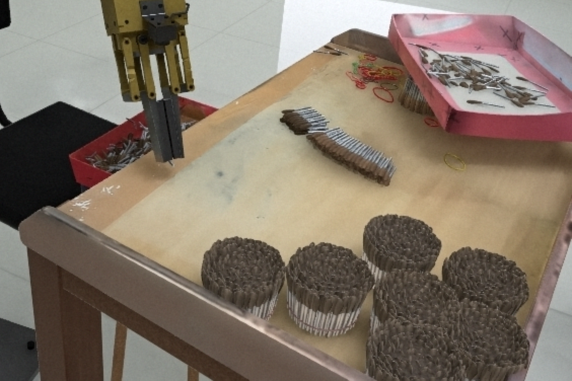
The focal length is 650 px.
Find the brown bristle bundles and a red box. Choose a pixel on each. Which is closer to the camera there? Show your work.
Brown bristle bundles: at (478, 335), depth ≈ 51.9 cm
Red box: at (89, 170), depth ≈ 99.5 cm
Depths: 51.9 < 99.5
Answer: brown bristle bundles
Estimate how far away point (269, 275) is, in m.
0.557
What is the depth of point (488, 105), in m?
0.874
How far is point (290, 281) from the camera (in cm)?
55.6
